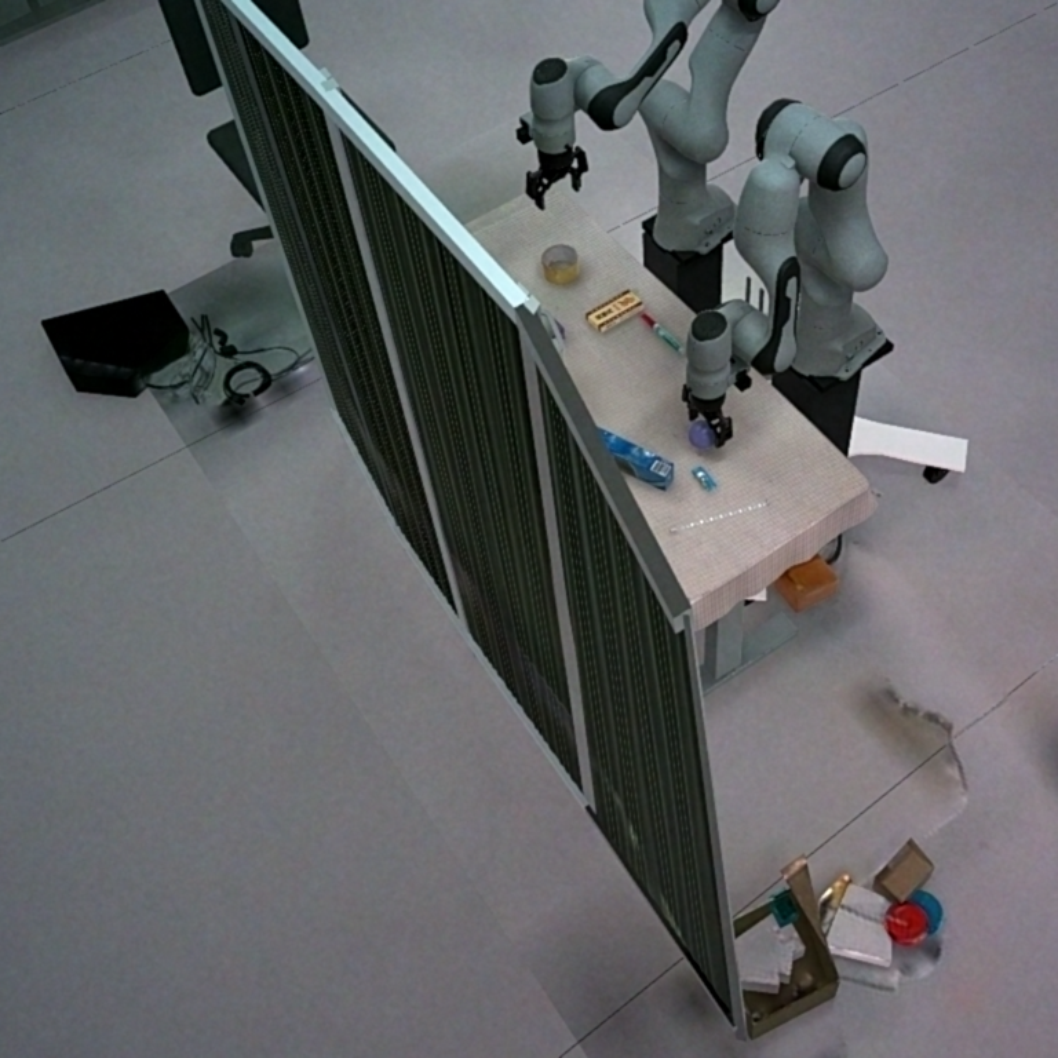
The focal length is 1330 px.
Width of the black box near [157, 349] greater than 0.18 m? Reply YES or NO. YES
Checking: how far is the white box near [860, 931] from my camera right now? Roughly 2.91 m from the viewpoint.
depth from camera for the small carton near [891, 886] About 2.94 m from the camera.
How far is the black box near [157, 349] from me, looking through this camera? 4.06 m from the camera.
